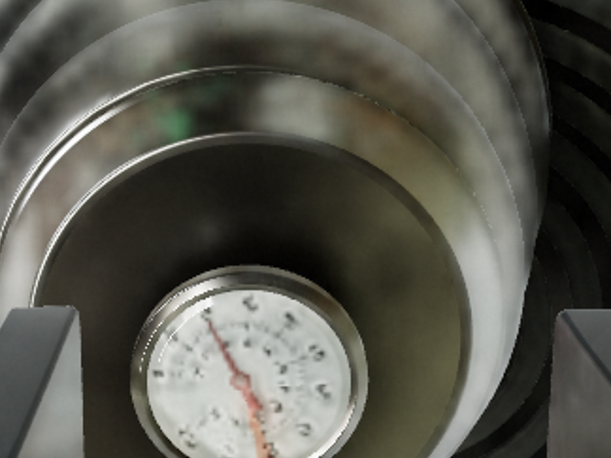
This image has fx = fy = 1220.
Between the silver gooseneck kettle at column 80, row 29 and the point at column 608, row 164, the one that lies farther from the camera is the point at column 608, row 164.
Between the point at column 577, row 179 and the point at column 136, row 287, the one that lies farther from the camera is the point at column 577, row 179.
Between the point at column 261, row 336 and the point at column 610, row 251, the one that lies farther from the camera is the point at column 610, row 251.
The point at column 114, row 57 is at a depth of 0.196 m.
The straight-line distance between the silver gooseneck kettle at column 80, row 29 and the point at column 608, row 164 is 0.180 m.
The point at column 170, row 212 appears at a camera distance of 0.188 m.
The actual distance between the point at column 170, row 212 and the point at column 261, row 336 is close to 0.025 m.
As the crow flies, the point at column 136, row 287 to the point at column 114, row 57 is 0.038 m.
